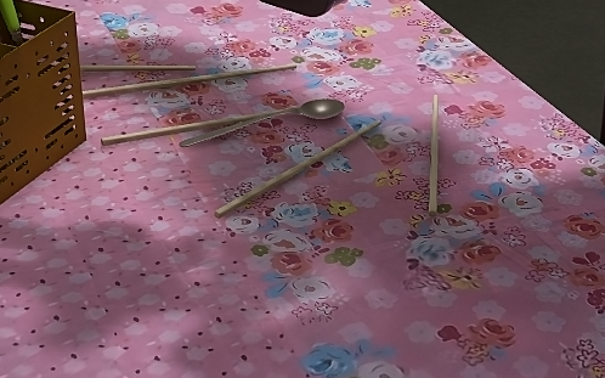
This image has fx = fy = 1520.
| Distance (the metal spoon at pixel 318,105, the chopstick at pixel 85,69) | 0.25m |
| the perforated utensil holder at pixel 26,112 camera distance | 1.33m |
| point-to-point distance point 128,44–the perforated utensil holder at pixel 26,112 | 0.30m |
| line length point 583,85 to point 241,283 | 2.06m |
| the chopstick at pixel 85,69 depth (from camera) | 1.55m |
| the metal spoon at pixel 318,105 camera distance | 1.47m |
